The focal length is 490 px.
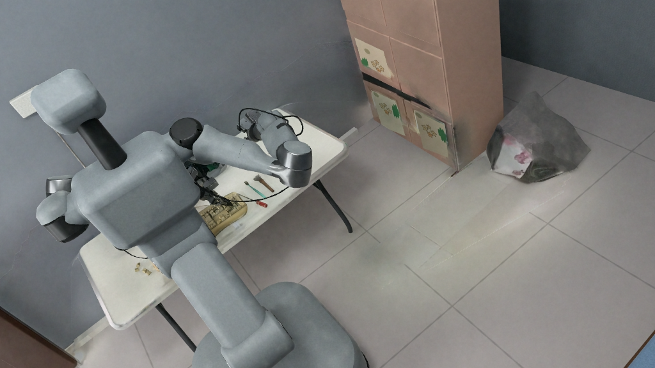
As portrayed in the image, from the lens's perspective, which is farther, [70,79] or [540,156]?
[540,156]

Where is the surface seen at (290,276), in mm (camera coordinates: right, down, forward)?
(-183, 459, 2446)

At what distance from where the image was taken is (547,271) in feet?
6.82

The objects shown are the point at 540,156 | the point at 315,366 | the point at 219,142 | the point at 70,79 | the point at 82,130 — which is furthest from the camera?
the point at 540,156

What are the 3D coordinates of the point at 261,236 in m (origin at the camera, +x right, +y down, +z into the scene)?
(-0.359, 0.285, 2.693)

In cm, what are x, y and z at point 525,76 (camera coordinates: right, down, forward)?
(120.3, -65.1, 299.3)

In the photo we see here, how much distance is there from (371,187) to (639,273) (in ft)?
4.26

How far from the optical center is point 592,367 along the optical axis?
5.821 ft

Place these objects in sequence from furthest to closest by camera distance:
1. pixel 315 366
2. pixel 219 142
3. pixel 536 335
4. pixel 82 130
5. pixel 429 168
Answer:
pixel 429 168 → pixel 536 335 → pixel 315 366 → pixel 219 142 → pixel 82 130

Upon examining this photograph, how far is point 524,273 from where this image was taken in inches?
82.83

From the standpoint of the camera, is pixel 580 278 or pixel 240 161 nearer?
pixel 240 161

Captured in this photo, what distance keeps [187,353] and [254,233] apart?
715mm

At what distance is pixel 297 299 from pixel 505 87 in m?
1.86

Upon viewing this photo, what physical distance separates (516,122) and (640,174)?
602mm

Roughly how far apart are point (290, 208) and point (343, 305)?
736mm

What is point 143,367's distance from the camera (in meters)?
2.32

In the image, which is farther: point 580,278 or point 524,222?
point 524,222

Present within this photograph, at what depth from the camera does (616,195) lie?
88.24 inches

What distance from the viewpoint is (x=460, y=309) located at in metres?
2.07

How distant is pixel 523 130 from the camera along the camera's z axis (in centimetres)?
247.1

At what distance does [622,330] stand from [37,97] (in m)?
2.06

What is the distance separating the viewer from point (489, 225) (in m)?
2.32

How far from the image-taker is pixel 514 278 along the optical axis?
2098 millimetres
